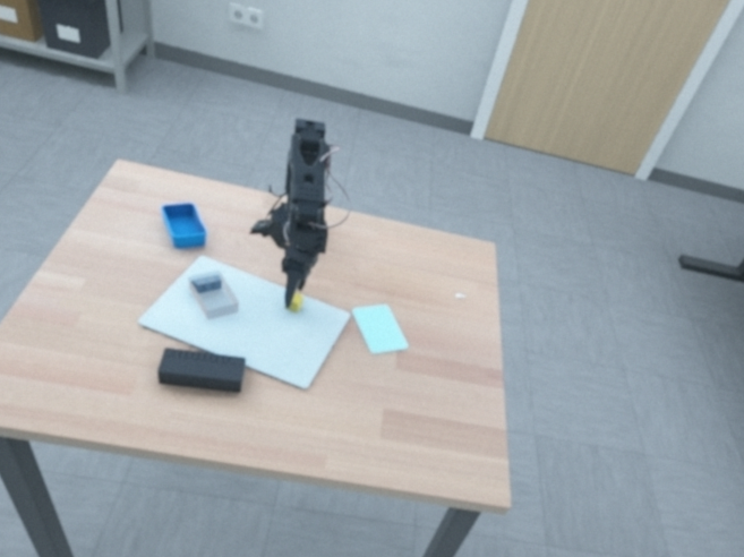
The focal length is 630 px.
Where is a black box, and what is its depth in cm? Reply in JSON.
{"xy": [221, 377], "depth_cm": 94.8}
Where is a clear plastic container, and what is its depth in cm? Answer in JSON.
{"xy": [225, 308], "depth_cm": 104.8}
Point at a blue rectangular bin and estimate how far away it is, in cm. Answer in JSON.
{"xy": [185, 221], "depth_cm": 120.2}
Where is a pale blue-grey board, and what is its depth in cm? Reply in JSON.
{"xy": [264, 332], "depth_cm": 106.1}
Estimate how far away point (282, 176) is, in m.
2.680
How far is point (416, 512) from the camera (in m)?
1.767
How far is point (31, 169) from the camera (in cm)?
233.3
